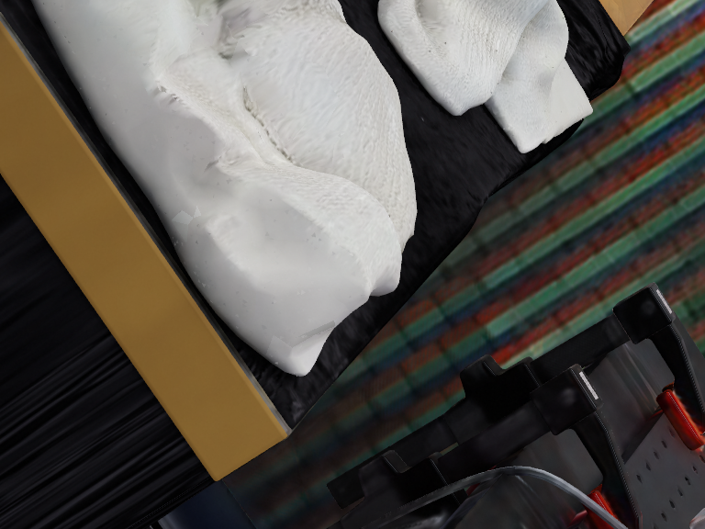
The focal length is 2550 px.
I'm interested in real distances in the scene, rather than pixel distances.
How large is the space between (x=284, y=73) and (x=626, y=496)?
393 mm

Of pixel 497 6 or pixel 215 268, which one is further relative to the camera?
pixel 497 6

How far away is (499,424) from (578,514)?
63 millimetres

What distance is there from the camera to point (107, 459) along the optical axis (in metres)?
1.011

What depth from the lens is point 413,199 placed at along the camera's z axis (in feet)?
3.430

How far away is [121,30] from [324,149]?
101 mm

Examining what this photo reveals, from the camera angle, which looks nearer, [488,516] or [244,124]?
[244,124]

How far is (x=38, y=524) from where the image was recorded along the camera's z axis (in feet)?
3.360

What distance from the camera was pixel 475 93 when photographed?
1.388m

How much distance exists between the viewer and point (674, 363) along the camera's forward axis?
1.523 m

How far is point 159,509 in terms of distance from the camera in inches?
39.80

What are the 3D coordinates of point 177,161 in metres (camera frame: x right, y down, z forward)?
(-0.067, -0.040, 0.978)

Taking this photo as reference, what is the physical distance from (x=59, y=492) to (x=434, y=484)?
0.358 meters

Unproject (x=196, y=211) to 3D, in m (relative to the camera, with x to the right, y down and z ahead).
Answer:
(-0.059, -0.020, 0.974)

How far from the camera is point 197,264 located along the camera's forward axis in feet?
3.185

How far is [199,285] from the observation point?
0.976m

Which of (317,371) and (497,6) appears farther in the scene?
(497,6)
